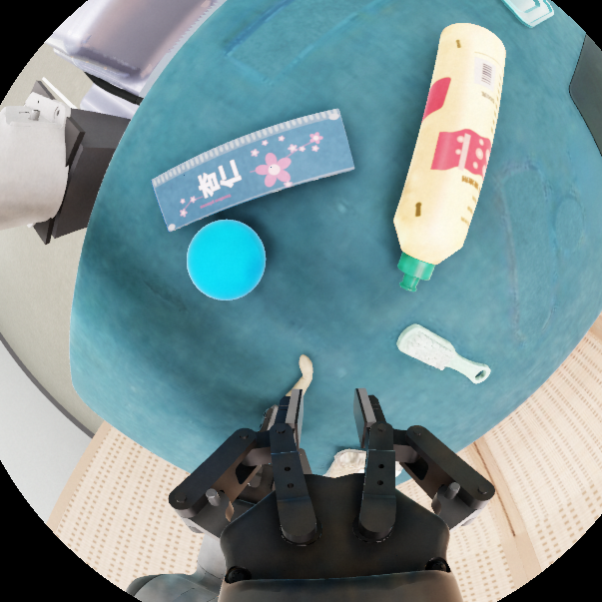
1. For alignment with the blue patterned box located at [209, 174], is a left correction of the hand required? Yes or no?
Yes
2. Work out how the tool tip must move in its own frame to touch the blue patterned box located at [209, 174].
Left by 9.0 cm, up by 15.7 cm, forward by 4.4 cm
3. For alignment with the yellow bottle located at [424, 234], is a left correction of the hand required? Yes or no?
No
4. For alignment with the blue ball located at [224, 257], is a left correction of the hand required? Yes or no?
Yes
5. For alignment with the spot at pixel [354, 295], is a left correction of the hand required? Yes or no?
No
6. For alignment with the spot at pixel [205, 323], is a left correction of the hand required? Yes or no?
Yes
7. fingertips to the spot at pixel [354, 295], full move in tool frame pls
Right by 2.7 cm, up by 5.3 cm, forward by 9.3 cm
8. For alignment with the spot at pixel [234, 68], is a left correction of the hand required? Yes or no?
Yes
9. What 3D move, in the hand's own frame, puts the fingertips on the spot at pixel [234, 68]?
Left by 8.0 cm, up by 26.0 cm, forward by 4.9 cm
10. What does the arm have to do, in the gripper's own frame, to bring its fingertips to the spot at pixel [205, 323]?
Left by 12.8 cm, up by 1.9 cm, forward by 9.9 cm
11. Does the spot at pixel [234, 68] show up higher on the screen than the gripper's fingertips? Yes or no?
Yes
